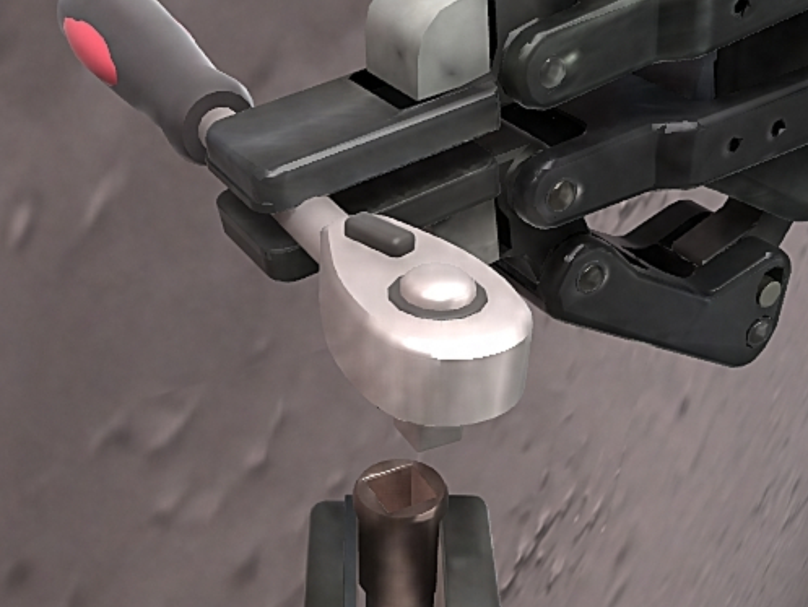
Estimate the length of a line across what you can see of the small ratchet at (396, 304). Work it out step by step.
Physical span: about 2.0 cm
Edge pixels: (336, 362), (457, 247)
Span in the image = sqrt((457 - 336)^2 + (362 - 247)^2) = 167 px
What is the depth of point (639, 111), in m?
0.176
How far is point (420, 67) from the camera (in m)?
0.154
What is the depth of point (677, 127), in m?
0.172
